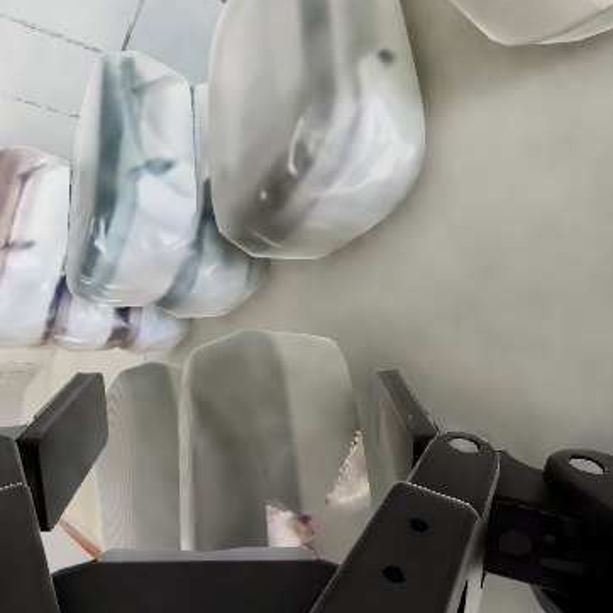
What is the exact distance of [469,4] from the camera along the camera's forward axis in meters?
0.099

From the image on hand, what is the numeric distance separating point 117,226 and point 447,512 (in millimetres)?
170

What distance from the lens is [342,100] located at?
134 millimetres

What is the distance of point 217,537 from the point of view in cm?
10.5

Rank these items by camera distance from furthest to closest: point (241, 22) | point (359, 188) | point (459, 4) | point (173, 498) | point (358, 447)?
point (173, 498), point (241, 22), point (359, 188), point (358, 447), point (459, 4)

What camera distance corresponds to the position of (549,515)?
79mm

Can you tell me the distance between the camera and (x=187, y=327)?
1.017 ft

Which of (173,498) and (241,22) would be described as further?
(173,498)

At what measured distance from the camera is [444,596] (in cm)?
5.1

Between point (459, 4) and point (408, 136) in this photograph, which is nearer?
point (459, 4)

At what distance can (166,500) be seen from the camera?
8.13 inches

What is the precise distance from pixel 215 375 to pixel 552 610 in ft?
0.271

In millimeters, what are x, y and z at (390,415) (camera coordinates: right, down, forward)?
(19, 25, 112)

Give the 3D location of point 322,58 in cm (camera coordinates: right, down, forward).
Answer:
(0.4, -7.5, 13.6)

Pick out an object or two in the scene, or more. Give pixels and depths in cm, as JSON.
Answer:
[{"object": "pink white container", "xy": [22, 178], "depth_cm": 26.4}, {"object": "blue container", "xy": [138, 173], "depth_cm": 19.3}]

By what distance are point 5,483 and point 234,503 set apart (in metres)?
0.051

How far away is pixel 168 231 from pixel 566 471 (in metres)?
0.170

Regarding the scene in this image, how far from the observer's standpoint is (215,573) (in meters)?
0.059
